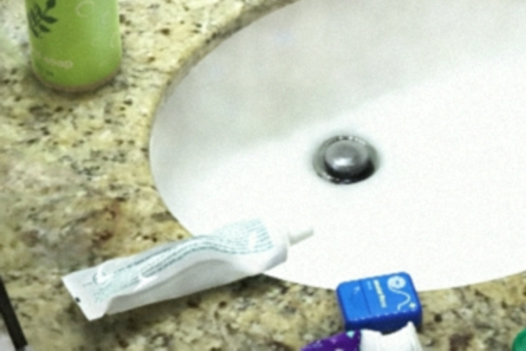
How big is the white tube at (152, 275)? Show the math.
Real size ≈ 14.6 cm
Endpoints: (75, 300), (288, 234)
Size in the image = √((288 − 75)² + (300 − 234)²) = 223 px
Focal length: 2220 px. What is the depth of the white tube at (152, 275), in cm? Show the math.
Depth = focal length × real size ÷ size in the image = 2220 × 14.6 ÷ 223 = 145.3 cm
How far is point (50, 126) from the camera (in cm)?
159.7
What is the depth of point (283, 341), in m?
1.436
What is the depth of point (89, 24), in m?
1.588
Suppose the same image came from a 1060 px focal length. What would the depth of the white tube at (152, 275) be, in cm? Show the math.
Depth = focal length × real size ÷ size in the image = 1060 × 14.6 ÷ 223 = 69.4 cm
